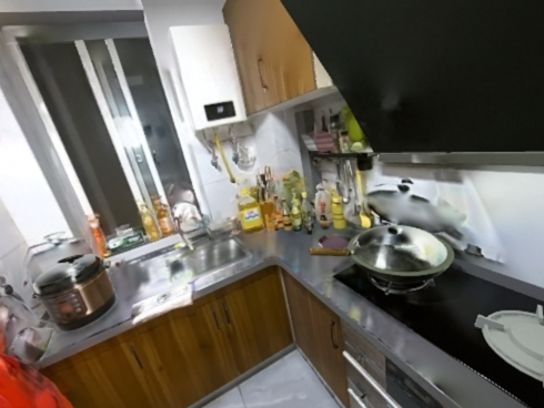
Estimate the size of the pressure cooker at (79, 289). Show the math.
True size ~ 34.0 cm
Edges: (57, 261), (100, 316)
Size in the image = sqrt((100 - 57)**2 + (316 - 261)**2) = 70 px
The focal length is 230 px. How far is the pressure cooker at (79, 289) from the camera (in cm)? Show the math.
Depth = focal length * true size / size in the image = 230 * 34.0 / 70 = 111.7 cm
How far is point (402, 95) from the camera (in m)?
0.854
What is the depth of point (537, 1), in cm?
48.1
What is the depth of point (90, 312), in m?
1.100
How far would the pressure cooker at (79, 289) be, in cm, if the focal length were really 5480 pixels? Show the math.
Depth = focal length * true size / size in the image = 5480 * 34.0 / 70 = 2661.7 cm
